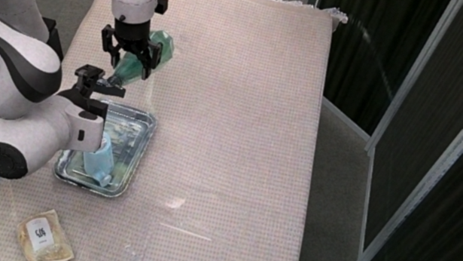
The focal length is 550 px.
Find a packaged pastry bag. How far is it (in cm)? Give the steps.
Location: (52, 244)
Edge pixels: (22, 251), (64, 232)
Size in pixels = √((64 − 22)² + (251 − 232)²) = 46 px
Real size ≈ 9.6 cm
Depth = focal length × real size ÷ size in pixels = 550 × 9.6 ÷ 46 = 114.8 cm
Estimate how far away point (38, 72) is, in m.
0.80
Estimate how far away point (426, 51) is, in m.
1.74
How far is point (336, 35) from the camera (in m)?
2.05
